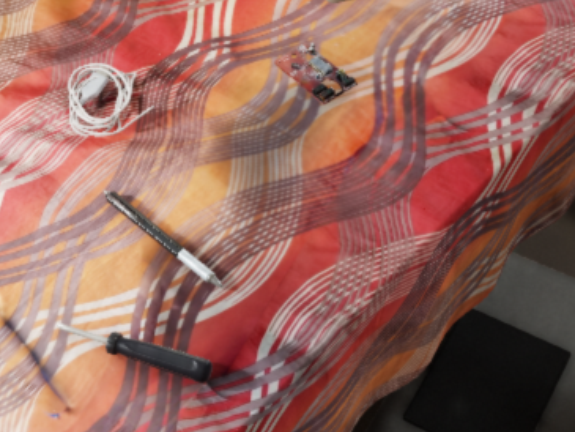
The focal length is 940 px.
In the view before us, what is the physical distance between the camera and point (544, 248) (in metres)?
1.653

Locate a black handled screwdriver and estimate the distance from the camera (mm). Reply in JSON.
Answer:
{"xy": [167, 361], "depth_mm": 669}

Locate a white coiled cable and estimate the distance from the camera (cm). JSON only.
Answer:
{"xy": [100, 81], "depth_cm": 84.2}

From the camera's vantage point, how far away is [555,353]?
130.4 cm

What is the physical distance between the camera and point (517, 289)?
1.374 m

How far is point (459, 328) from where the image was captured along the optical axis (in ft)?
4.355

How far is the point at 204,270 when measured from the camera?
0.726 m

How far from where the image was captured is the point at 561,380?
1.287 meters
